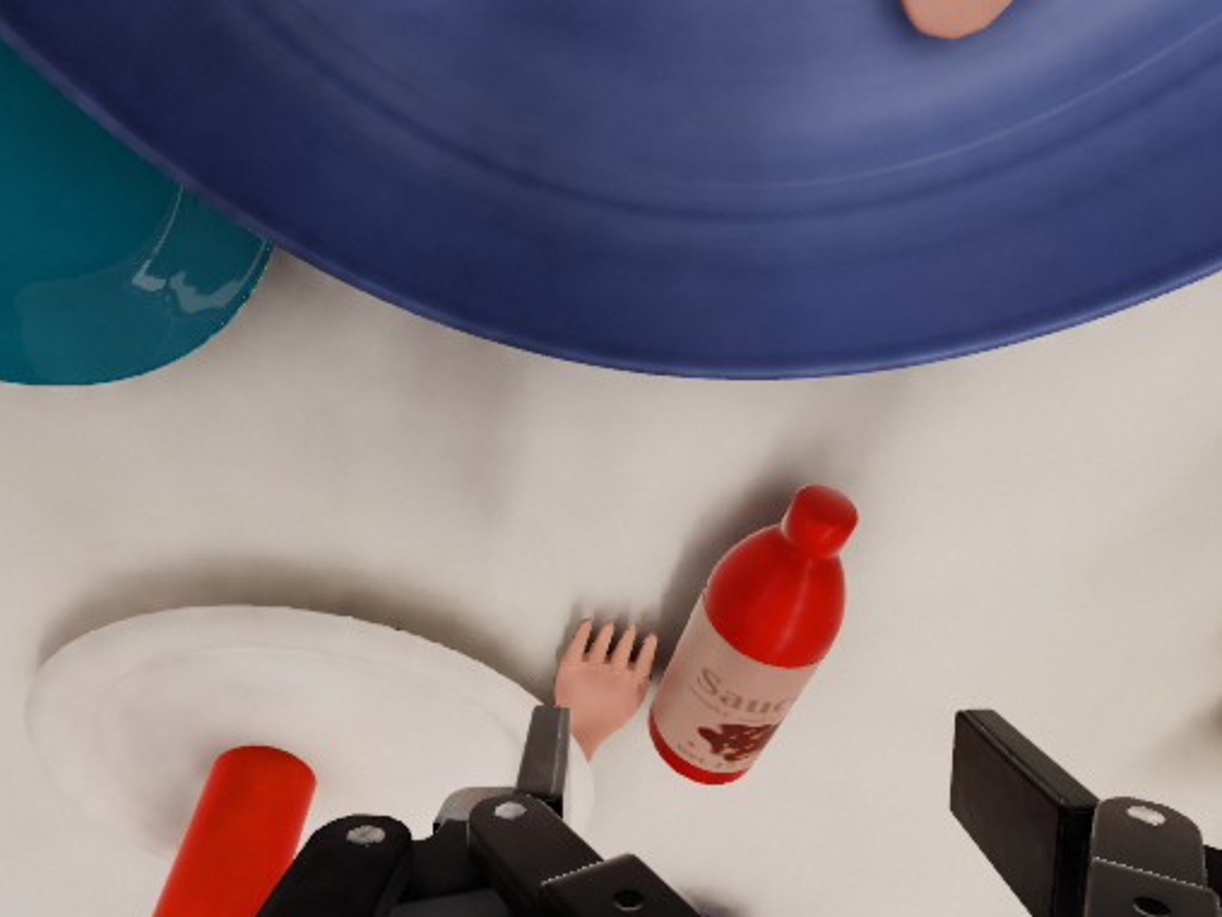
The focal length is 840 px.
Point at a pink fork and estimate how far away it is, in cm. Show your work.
Position in the image: (600, 677)
Endpoints: (556, 676), (642, 704)
Span in pixels = sqrt((642 - 556)**2 + (704 - 676)**2) = 90 px
True span ~ 2.8 cm
Depth = focal length * true span / span in pixels = 840 * 2.8 / 90 = 26.1 cm
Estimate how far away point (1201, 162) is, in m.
0.127
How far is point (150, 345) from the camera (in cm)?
16.1
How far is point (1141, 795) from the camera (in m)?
0.293
